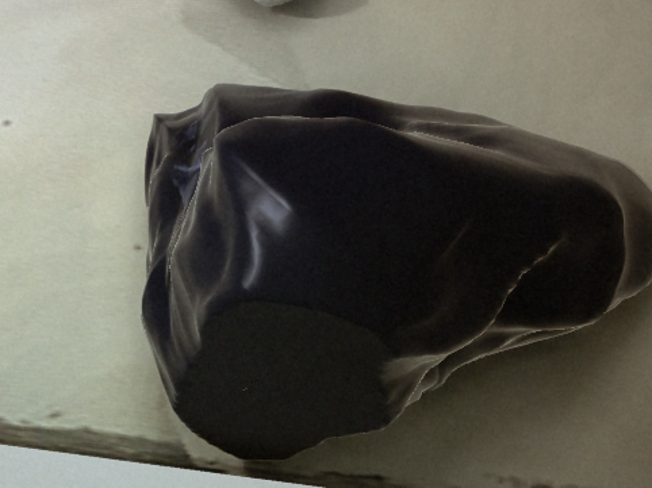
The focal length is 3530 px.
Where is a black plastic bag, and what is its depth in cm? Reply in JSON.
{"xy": [315, 304], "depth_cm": 138.8}
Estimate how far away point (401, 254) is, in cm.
140.5
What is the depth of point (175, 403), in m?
1.48
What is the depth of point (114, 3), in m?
1.66
